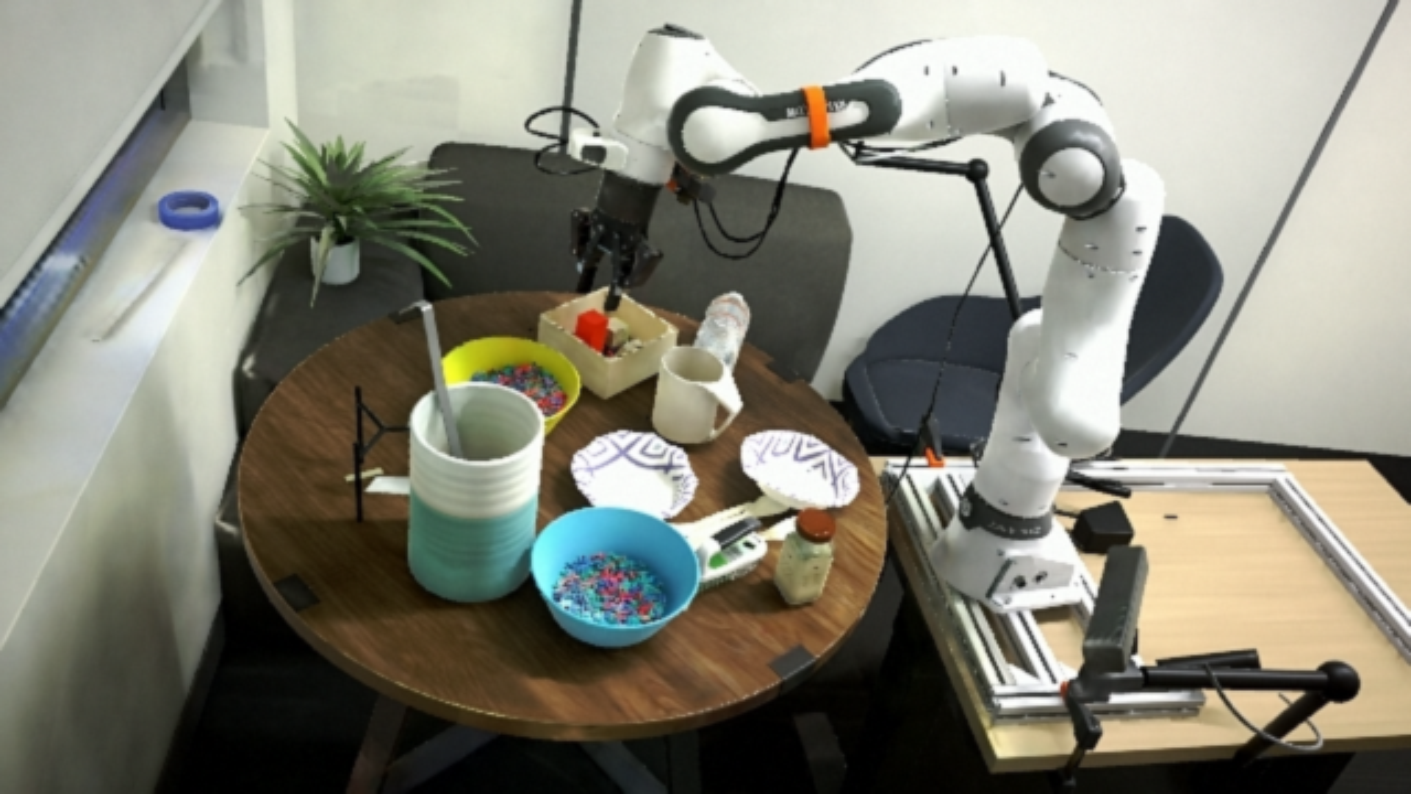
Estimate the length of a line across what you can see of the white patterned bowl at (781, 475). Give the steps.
Real size ≈ 15.0 cm
Edges: (741, 456), (859, 486)
Size in pixels = sqrt((859 - 741)^2 + (486 - 456)^2) = 122 px
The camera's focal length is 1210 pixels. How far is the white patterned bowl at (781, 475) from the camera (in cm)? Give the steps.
Depth = focal length * real size / size in pixels = 1210 * 15.0 / 122 = 148.8 cm
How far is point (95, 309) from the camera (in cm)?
187.0
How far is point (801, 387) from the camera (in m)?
1.679
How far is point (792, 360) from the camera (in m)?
2.896
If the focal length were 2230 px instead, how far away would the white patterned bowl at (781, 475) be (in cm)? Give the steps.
Depth = focal length * real size / size in pixels = 2230 * 15.0 / 122 = 274.2 cm
